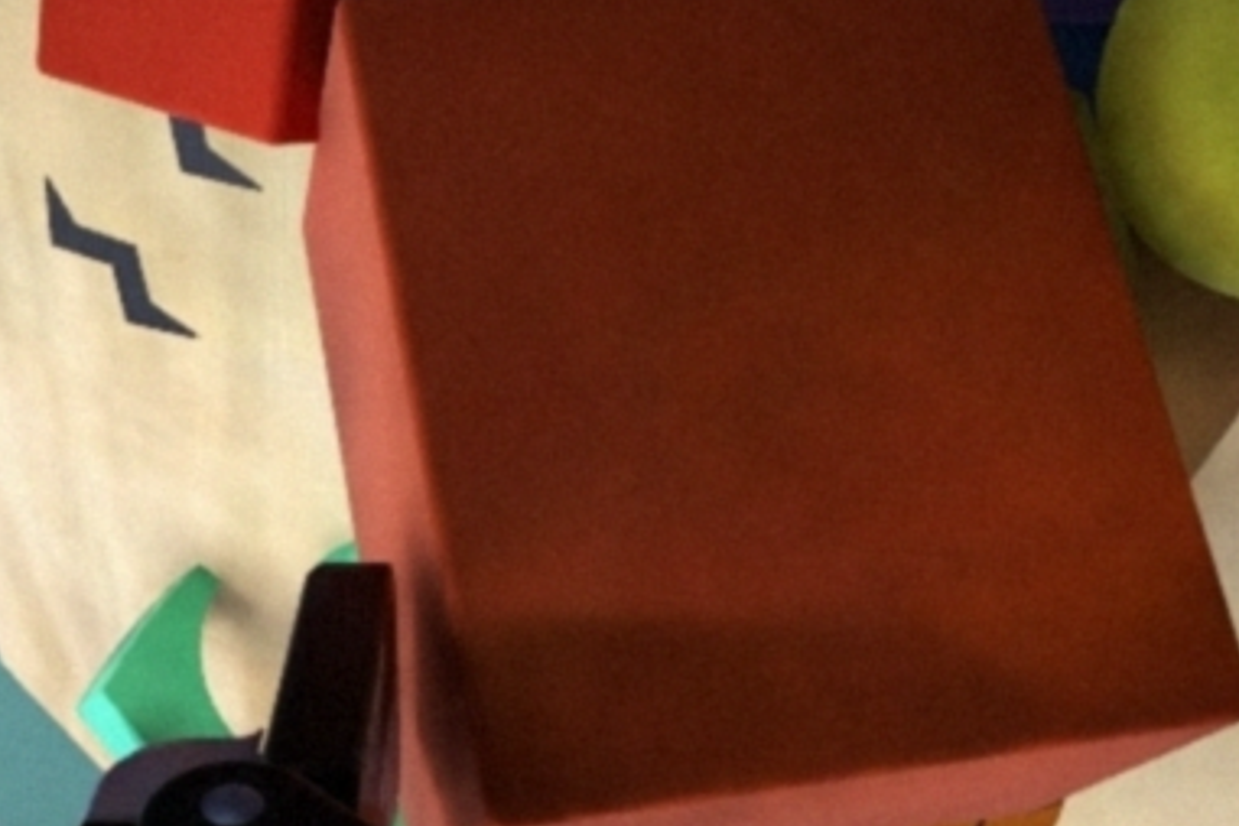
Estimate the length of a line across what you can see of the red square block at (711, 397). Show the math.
True size ≈ 7.2 cm
Opposite edges: (341, 461), (1140, 324)
Apparent size = sqrt((1140 - 341)^2 + (461 - 324)^2) = 811 px
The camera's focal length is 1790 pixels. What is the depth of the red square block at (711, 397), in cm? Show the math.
Distance = focal length * true size / apparent size = 1790 * 7.2 / 811 = 15.9 cm
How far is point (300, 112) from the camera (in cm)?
16.8
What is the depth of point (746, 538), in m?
0.144
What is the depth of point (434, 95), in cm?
15.2
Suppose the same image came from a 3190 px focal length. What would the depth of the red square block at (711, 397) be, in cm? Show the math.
Distance = focal length * true size / apparent size = 3190 * 7.2 / 811 = 28.3 cm
